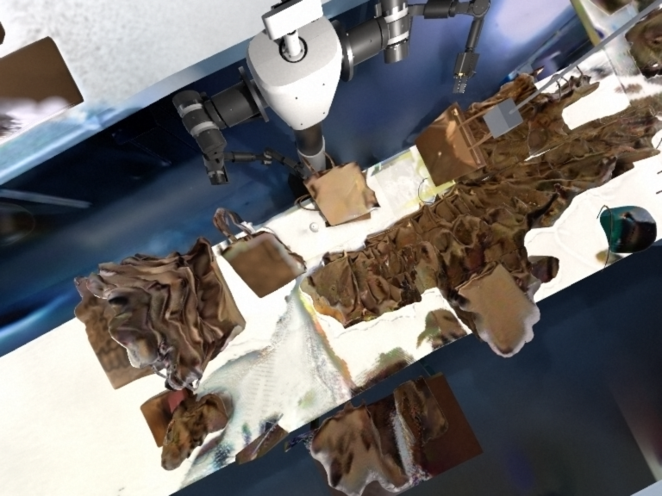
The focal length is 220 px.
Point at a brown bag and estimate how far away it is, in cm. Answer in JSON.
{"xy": [452, 150], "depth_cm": 123.5}
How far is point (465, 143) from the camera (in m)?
1.182
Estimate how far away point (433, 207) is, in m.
1.292
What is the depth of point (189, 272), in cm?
111.5
